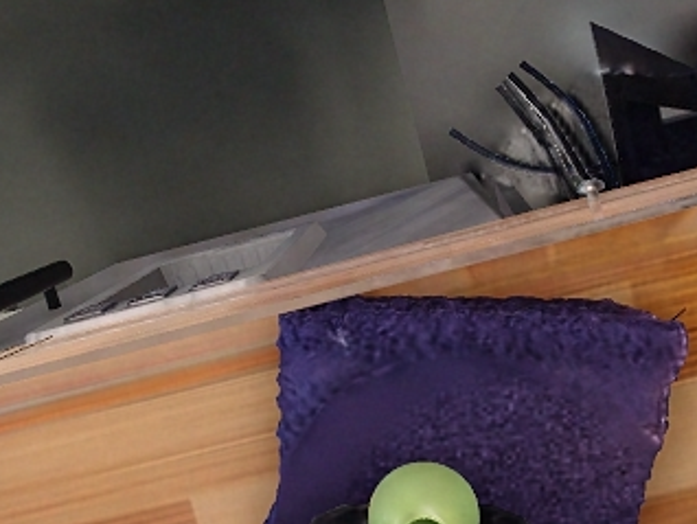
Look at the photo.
Looking through the camera, the surface at (x=218, y=64) is about 71.6 cm away.
The spatula at (x=430, y=498) is at a depth of 15.9 cm.
The surface at (x=610, y=354) is at a depth of 19.1 cm.
